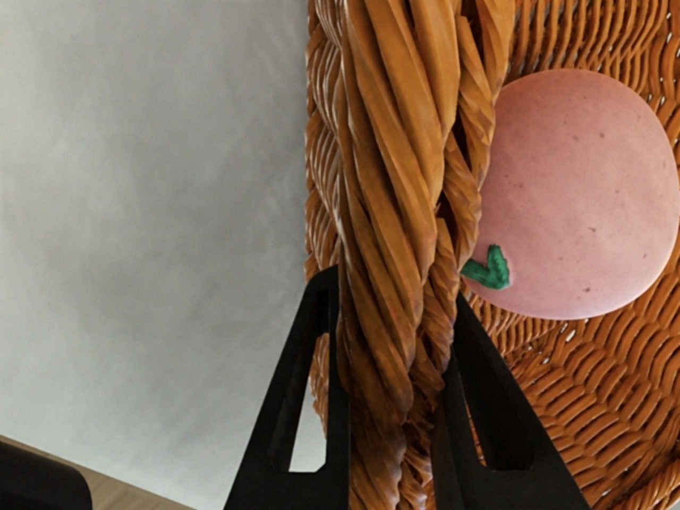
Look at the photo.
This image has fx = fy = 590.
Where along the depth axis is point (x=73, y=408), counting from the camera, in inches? roughly 8 in
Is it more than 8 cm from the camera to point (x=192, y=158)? yes
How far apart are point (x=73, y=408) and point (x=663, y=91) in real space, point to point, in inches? roughly 9 in
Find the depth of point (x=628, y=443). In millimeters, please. roughly 246 mm
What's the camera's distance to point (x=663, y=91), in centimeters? roughly 20 cm
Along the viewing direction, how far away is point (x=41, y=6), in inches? roughly 5 in
